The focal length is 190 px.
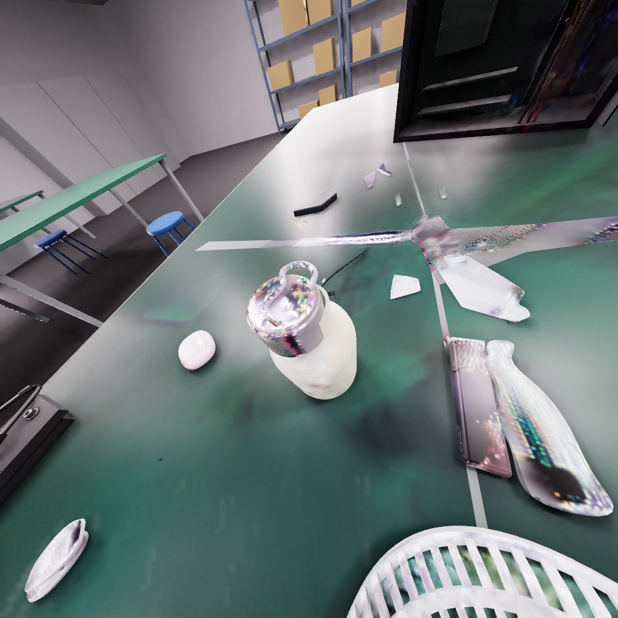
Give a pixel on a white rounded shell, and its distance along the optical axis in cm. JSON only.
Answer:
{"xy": [57, 549], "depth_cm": 15.7}

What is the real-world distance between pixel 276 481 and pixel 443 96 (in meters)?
0.918

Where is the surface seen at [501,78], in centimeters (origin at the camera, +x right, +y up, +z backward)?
(46.3, 55.5, -44.7)

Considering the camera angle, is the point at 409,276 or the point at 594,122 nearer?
the point at 409,276

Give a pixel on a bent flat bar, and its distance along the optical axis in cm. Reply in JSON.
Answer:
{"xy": [317, 204], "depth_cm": 43.2}

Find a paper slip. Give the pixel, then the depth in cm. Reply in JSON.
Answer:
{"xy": [413, 286], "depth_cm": 25.4}

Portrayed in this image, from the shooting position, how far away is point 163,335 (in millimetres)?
313

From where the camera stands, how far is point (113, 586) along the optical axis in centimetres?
15.2

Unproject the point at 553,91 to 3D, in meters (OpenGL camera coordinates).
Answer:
(0.629, 0.559, -0.477)

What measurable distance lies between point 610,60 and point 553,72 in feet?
0.638

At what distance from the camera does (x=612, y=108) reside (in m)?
0.336

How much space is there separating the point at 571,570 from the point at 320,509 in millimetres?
139

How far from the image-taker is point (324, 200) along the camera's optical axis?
437mm

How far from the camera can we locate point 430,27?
0.453m

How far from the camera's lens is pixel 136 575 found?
0.153 metres

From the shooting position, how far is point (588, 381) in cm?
15.9

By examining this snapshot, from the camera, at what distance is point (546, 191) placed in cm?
30.9

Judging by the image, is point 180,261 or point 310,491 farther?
point 180,261

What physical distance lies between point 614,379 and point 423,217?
29.6cm

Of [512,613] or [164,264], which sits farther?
[164,264]
